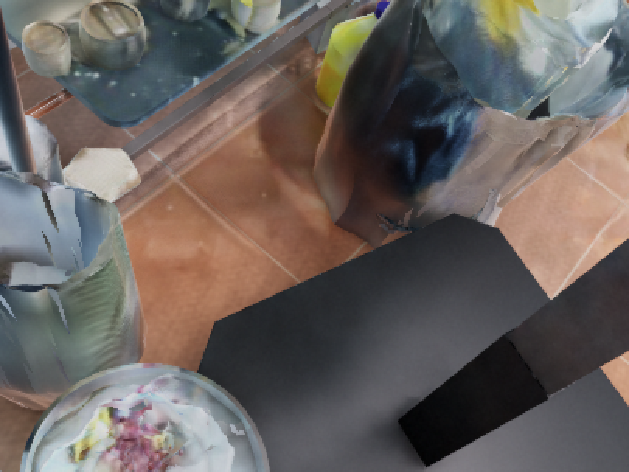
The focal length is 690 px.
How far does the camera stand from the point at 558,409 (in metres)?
1.086

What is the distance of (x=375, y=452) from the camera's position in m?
0.984

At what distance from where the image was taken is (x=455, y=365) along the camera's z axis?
108.4cm

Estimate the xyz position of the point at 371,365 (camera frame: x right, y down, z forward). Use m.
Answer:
(0.089, 0.201, 1.052)

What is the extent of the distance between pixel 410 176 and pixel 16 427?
797 millimetres

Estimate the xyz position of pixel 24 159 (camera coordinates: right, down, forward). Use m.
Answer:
(-0.340, -0.089, 0.819)

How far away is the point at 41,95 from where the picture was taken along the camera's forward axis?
1468mm

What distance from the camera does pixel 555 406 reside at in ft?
3.568

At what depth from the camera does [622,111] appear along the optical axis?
3.875 ft

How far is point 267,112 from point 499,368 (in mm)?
985

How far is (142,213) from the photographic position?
138.3 cm

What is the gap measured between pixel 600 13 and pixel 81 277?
0.875 metres

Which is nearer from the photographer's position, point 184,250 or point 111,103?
point 111,103

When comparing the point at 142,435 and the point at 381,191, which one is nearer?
the point at 142,435

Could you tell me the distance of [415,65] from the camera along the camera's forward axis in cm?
112.3

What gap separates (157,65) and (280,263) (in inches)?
18.18

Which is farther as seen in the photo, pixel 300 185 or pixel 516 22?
pixel 300 185
